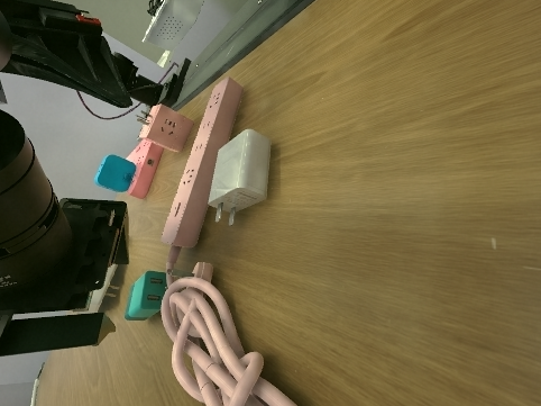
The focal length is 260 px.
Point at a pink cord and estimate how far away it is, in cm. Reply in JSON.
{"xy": [238, 389], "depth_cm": 12.2}
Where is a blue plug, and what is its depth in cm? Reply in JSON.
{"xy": [119, 171], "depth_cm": 50.6}
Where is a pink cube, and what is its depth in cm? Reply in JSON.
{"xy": [161, 123], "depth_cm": 41.8}
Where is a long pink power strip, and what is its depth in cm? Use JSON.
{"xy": [175, 229], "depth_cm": 26.3}
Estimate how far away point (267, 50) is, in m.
0.32
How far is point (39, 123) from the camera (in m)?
0.78
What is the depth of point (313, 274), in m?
0.15
